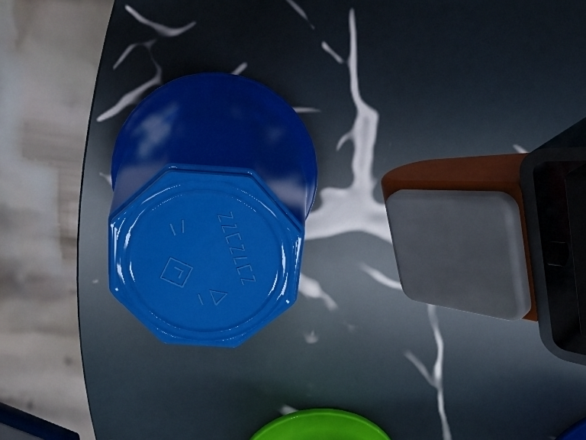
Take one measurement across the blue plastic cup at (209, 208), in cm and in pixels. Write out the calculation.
Physical size ≈ 4.8 cm
Edges: (111, 202), (309, 215)
Size in pixels = √((309 − 111)² + (215 − 202)²) = 198 px
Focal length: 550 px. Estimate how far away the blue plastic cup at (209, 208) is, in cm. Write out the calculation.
Depth = focal length × physical size / size in pixels = 550 × 4.8 / 198 = 13.3 cm
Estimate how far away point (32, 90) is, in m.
0.89
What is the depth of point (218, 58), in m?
0.19
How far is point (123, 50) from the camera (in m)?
0.19
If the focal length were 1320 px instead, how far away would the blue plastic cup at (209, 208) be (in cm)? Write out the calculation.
Depth = focal length × physical size / size in pixels = 1320 × 4.8 / 198 = 32.0 cm
